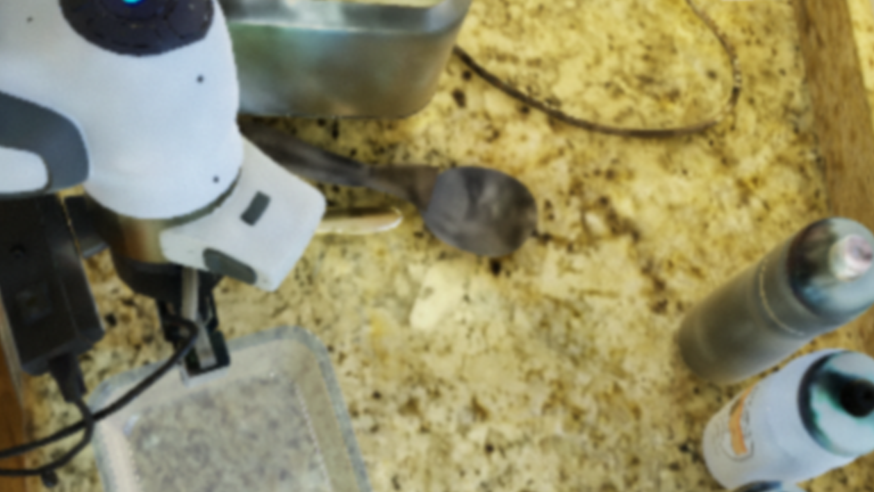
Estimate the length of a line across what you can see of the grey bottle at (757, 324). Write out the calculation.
Physical size ~ 6.9 cm
Edges: (729, 278), (780, 361)
Size in pixels = sqrt((780 - 729)**2 + (361 - 278)**2) = 97 px
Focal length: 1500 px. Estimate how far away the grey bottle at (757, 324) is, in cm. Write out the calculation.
Distance from the camera = focal length * physical size / size in pixels = 1500 * 6.9 / 97 = 106.7 cm
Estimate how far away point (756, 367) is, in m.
1.09
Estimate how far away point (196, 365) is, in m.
0.89
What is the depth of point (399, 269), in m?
1.12
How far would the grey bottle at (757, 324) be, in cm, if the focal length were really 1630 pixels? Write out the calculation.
Distance from the camera = focal length * physical size / size in pixels = 1630 * 6.9 / 97 = 115.9 cm
